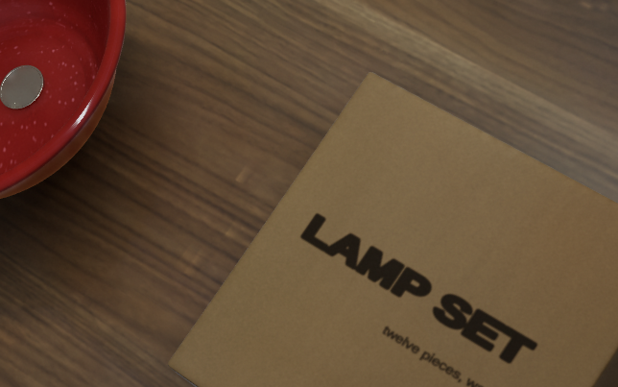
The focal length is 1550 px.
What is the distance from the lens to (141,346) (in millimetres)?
739

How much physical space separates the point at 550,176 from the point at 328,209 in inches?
3.59

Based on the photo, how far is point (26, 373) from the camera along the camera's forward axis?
0.752 meters

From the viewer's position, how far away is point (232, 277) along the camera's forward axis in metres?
0.641

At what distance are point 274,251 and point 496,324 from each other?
99 millimetres

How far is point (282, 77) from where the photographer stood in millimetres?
773

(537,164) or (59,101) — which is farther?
(59,101)

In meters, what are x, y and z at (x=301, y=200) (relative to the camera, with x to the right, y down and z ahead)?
(-0.003, 0.003, 0.645)

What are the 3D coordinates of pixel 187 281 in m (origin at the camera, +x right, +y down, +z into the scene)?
(-0.058, 0.042, 0.745)

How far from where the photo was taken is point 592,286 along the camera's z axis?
594mm

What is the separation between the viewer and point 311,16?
781 mm

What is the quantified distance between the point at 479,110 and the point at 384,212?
124 mm

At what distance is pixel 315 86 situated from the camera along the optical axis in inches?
30.13

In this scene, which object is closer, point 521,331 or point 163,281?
point 521,331

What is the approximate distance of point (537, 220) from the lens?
2.001 ft

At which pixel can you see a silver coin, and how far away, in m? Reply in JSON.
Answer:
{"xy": [20, 79], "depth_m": 0.762}

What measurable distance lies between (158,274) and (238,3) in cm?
14.9

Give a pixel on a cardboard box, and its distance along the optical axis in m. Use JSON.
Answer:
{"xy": [414, 267], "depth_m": 0.618}
